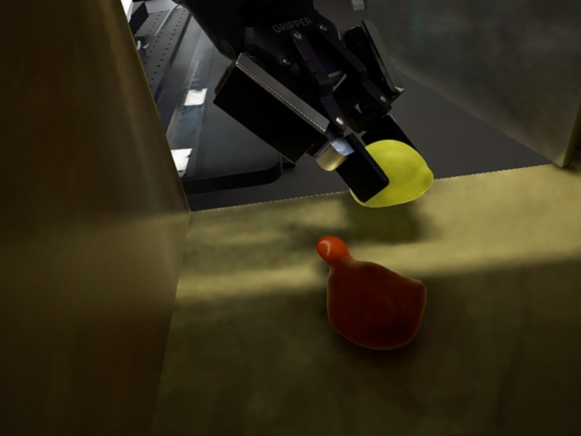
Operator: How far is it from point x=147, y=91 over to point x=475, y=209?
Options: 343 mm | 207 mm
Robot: 207 mm
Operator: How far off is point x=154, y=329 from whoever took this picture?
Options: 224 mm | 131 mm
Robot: 224 mm
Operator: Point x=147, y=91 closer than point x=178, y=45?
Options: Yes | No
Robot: Yes
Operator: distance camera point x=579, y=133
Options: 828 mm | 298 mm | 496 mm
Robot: 298 mm
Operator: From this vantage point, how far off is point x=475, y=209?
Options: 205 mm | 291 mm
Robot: 291 mm
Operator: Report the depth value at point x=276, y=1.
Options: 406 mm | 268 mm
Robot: 268 mm
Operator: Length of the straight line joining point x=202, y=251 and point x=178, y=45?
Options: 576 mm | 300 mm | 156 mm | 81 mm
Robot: 576 mm
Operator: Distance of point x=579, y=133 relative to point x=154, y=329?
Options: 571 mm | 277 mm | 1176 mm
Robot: 277 mm
